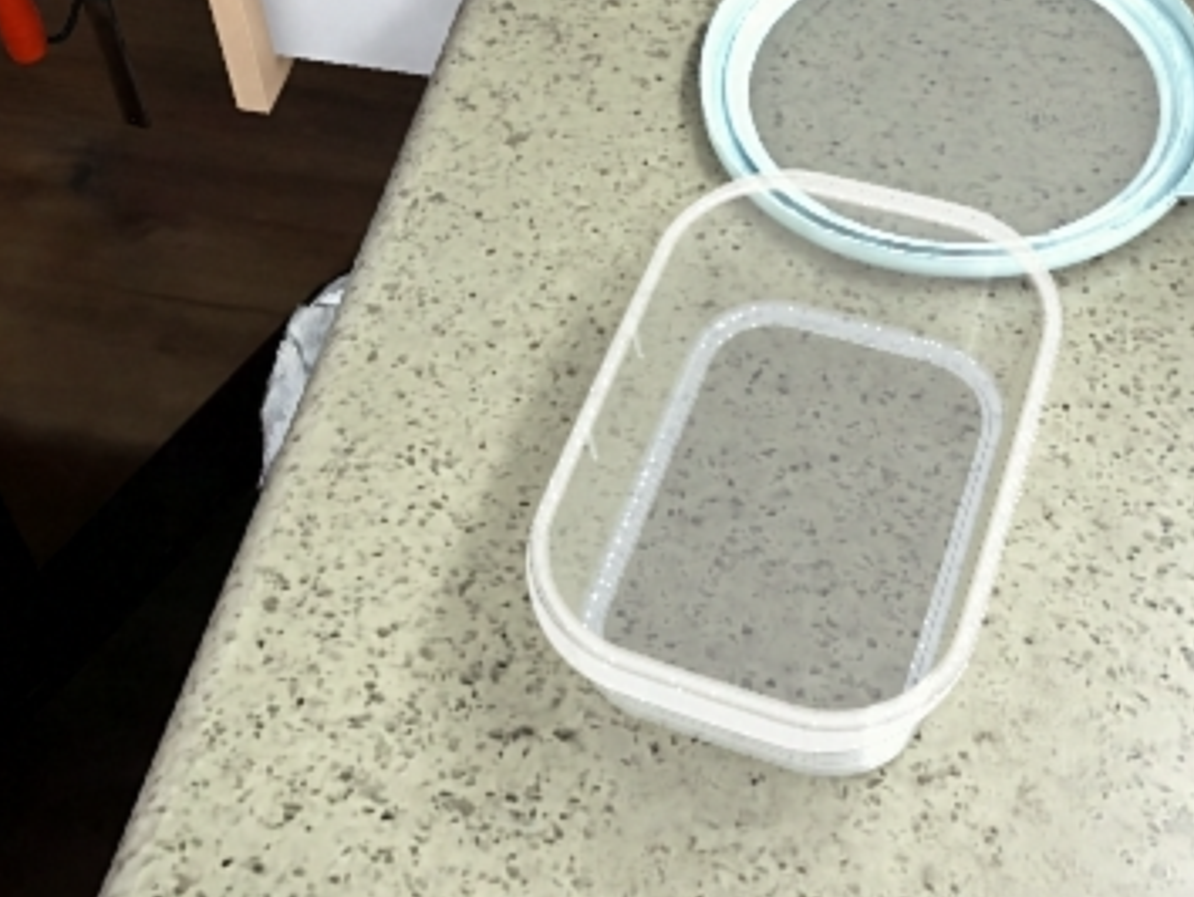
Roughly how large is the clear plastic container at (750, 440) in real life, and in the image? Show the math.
Actual span ≈ 19.0 cm
Edge pixels: (701, 739), (886, 186)
Span in pixels = √((886 - 701)² + (739 - 186)²) = 583 px
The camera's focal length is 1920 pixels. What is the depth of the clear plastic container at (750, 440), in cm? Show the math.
Distance = focal length × actual span / span in pixels = 1920 × 19.0 / 583 = 62.6 cm
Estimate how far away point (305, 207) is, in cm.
189.7
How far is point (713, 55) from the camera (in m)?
0.755
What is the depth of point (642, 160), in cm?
73.4
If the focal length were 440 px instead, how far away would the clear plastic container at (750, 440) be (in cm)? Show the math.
Distance = focal length × actual span / span in pixels = 440 × 19.0 / 583 = 14.3 cm
